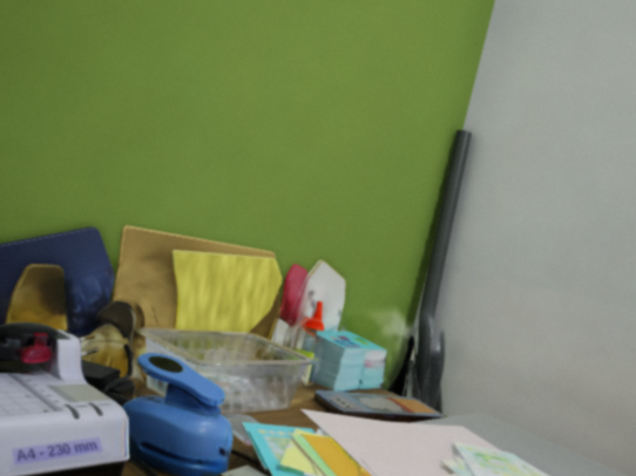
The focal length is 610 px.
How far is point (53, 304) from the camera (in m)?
0.557
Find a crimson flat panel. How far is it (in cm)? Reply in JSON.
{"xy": [291, 283], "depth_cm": 79.1}
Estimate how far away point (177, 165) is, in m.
0.632
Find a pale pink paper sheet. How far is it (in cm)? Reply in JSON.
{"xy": [405, 462], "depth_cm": 52.7}
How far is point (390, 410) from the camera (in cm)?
74.1
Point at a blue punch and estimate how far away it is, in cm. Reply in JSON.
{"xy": [159, 439], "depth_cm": 45.6}
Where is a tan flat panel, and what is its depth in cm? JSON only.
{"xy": [153, 274], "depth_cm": 63.6}
